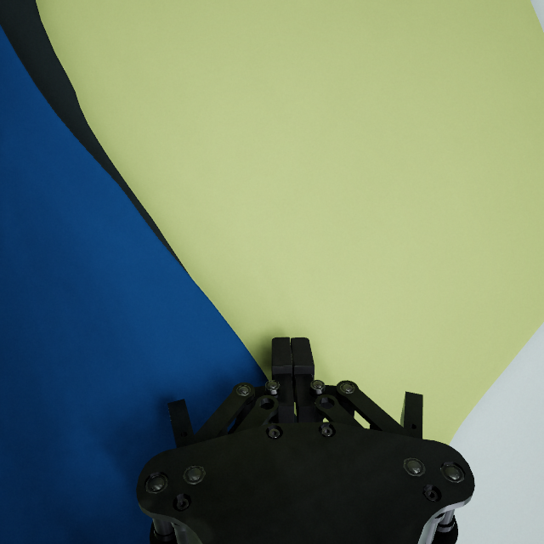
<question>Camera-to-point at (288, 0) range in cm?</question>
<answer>19.0</answer>
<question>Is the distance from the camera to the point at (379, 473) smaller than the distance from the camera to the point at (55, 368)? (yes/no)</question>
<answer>yes</answer>
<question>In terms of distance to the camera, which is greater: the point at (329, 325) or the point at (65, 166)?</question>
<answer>point at (329, 325)</answer>
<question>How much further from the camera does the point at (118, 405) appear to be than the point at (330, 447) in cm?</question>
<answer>2.5</answer>
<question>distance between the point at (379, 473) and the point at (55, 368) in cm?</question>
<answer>10.3</answer>
